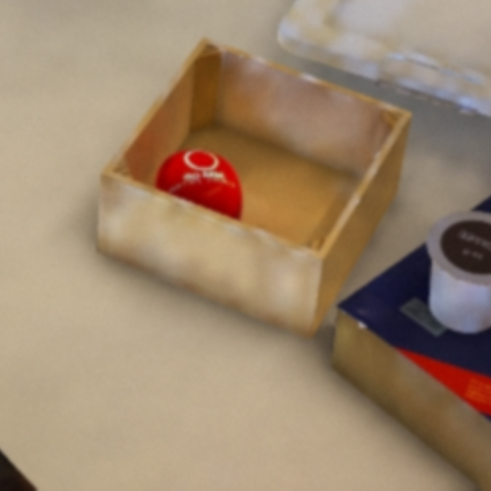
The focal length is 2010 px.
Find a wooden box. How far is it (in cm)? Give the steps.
Position in the image: (288, 271)
Endpoints: (132, 133), (374, 231)
Size in pixels = sqrt((374 - 132)^2 + (231 - 133)^2) = 261 px
True size ≈ 14.9 cm
Distance = focal length * true size / size in pixels = 2010 * 14.9 / 261 = 114.7 cm
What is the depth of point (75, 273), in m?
1.119
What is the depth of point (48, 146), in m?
1.192
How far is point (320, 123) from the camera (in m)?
1.170
